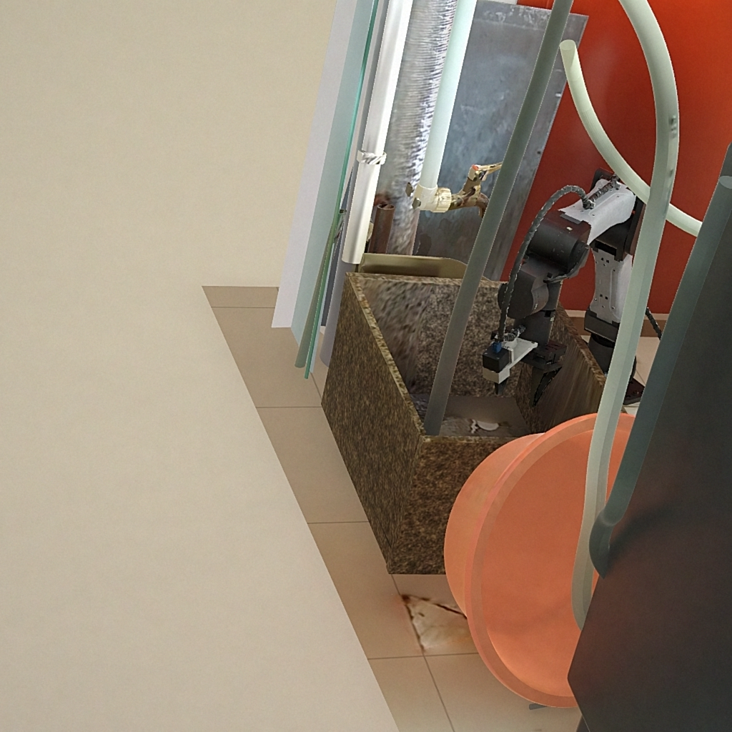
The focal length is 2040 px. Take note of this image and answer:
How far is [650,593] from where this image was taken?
8.030 feet

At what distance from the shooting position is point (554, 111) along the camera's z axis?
3.320 metres

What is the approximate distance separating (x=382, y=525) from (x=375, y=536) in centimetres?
3.5

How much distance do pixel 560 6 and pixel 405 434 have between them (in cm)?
72.0

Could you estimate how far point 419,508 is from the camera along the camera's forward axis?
2866 millimetres

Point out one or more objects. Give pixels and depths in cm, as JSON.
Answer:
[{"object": "plumbing fitting", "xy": [447, 201], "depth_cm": 285.8}]

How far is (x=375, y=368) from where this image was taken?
3000mm

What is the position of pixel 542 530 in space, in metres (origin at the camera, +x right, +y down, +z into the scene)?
(0.247, 0.231, 2.865)

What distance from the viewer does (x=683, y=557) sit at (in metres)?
2.363

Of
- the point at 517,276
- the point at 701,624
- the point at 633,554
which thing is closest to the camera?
the point at 701,624

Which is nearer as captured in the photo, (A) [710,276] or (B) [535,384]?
(A) [710,276]

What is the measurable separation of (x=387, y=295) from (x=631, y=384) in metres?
0.543

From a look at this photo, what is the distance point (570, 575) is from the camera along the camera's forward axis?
2907 mm

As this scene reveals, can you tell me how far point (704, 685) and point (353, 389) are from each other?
37.58 inches

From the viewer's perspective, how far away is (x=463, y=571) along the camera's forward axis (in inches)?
105.74

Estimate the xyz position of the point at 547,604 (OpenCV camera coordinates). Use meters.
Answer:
(0.256, 0.337, 2.894)

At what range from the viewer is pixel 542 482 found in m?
2.851

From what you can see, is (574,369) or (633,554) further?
(574,369)
